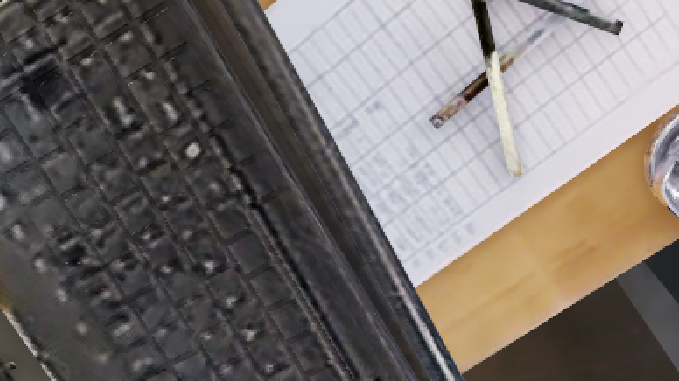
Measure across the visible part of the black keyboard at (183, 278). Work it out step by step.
Actual size ≈ 16.0 cm
Opposite edges: (43, 367), (310, 199)
Size in pixels = √((310 − 43)² + (367 − 199)²) = 315 px
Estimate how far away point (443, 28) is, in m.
0.559
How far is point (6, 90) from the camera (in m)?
0.388
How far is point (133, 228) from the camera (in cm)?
40.5
